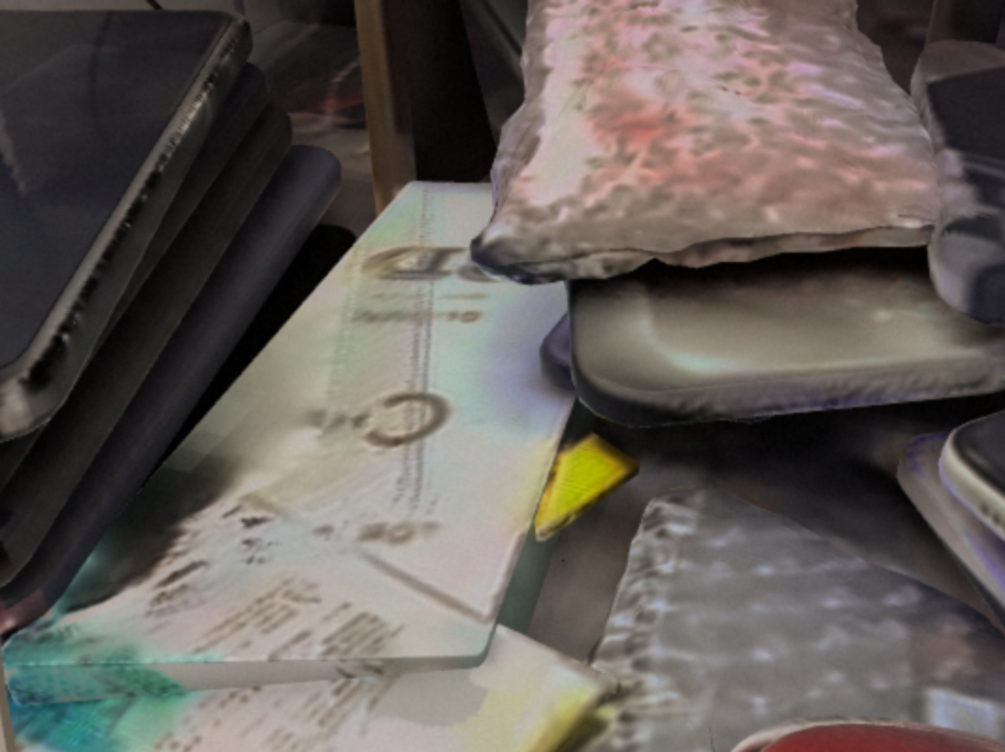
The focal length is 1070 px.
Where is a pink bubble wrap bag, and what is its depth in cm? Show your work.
Pixel: (649, 93)
Opposite edges: (499, 143), (931, 143)
Span in the image = 931 − 499 = 432 px
True span ≈ 7.5 cm
Depth = focal length × true span ÷ span in the image = 1070 × 7.5 ÷ 432 = 18.6 cm
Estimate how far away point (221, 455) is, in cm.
18.7
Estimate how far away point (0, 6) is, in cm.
31.6
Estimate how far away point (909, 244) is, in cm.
17.6
